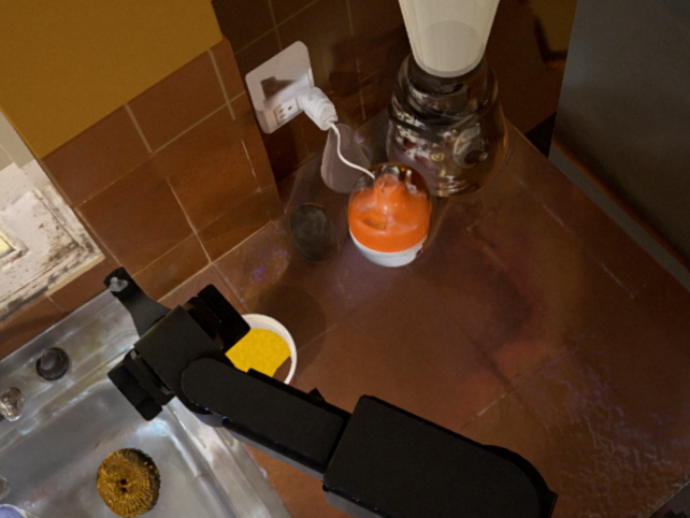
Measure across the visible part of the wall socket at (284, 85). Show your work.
Real span ≈ 8.4 cm
Edges: (254, 106), (311, 69)
Span in pixels = √((311 − 254)² + (106 − 69)²) = 68 px
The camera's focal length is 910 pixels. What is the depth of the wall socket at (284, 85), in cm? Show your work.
Depth = focal length × real span ÷ span in pixels = 910 × 8.4 ÷ 68 = 112.4 cm
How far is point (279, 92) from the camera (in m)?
1.112
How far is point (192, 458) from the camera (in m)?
1.294
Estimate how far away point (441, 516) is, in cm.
70.0
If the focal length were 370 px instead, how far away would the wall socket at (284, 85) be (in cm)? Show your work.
Depth = focal length × real span ÷ span in pixels = 370 × 8.4 ÷ 68 = 45.7 cm
